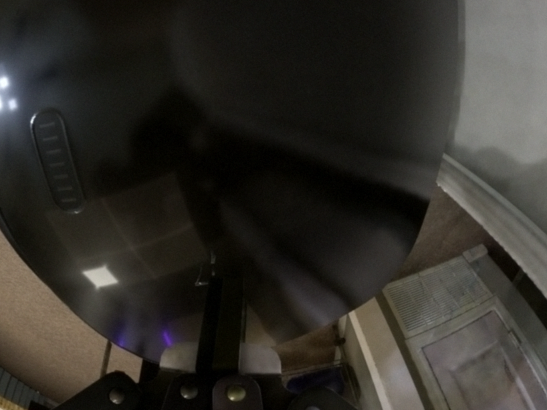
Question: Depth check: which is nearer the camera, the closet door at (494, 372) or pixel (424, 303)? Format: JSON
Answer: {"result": "closet door at (494, 372)"}

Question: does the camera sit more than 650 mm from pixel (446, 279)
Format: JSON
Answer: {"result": true}

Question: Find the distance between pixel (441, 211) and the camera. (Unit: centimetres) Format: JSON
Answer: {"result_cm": 106.8}

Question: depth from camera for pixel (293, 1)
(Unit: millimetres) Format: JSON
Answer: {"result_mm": 75}

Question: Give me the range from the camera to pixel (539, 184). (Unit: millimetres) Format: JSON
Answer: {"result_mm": 193}

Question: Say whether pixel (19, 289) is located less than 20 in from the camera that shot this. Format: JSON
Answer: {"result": false}

